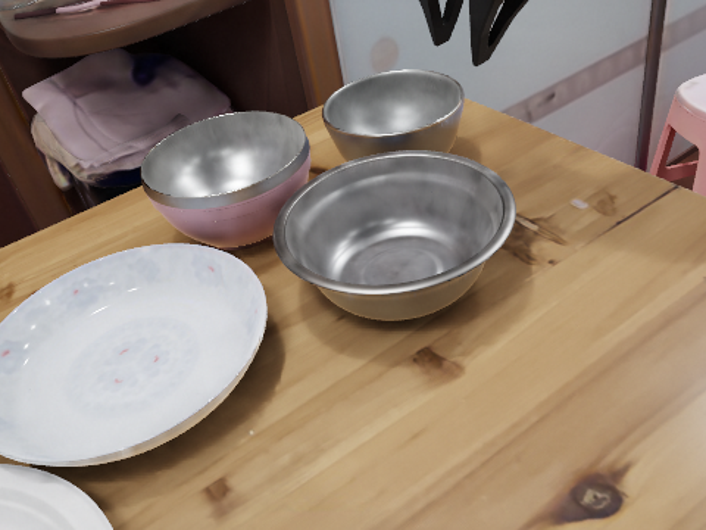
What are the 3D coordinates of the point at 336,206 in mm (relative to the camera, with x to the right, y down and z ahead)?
(-12, -42, 499)

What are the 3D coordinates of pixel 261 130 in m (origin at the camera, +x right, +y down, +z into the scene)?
(-0.074, -0.109, 0.564)

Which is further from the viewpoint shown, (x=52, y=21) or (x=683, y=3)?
(x=683, y=3)

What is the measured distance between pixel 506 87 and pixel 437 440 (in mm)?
990

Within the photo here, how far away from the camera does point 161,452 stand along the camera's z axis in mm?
390

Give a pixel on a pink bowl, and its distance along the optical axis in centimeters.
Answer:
(216, 170), 56.9 centimeters

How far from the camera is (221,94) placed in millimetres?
1234

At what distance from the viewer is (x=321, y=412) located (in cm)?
39.4

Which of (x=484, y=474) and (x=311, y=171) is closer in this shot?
(x=484, y=474)

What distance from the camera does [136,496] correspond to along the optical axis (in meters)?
0.370

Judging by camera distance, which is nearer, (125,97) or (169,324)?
(169,324)

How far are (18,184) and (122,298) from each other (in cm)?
109.6

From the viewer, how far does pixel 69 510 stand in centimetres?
34.6

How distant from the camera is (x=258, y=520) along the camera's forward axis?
347mm

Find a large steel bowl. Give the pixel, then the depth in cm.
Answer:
(400, 215), 51.2 cm

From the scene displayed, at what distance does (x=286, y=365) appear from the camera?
0.427m

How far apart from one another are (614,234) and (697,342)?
107 mm

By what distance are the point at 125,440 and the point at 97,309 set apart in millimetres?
125

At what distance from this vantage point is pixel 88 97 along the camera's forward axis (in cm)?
123.6
